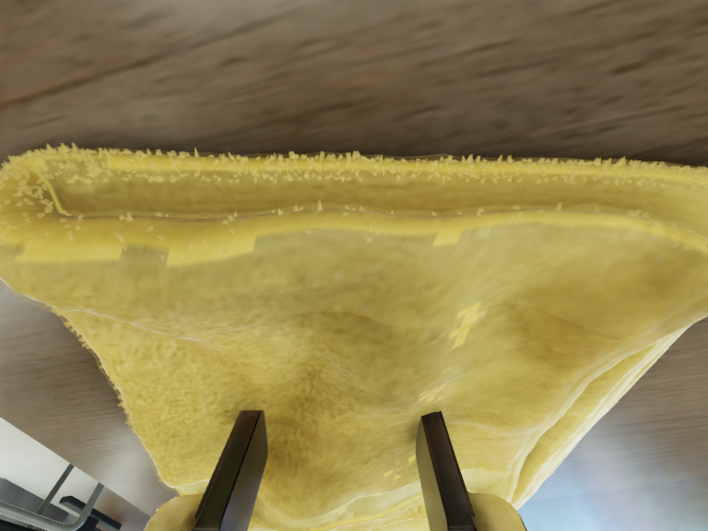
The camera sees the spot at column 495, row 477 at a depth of 0.141m.
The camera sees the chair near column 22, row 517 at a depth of 0.863m.
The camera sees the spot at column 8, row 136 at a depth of 0.073m.
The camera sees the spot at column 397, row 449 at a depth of 0.116m.
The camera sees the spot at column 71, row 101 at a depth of 0.069m.
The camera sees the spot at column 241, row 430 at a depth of 0.100m.
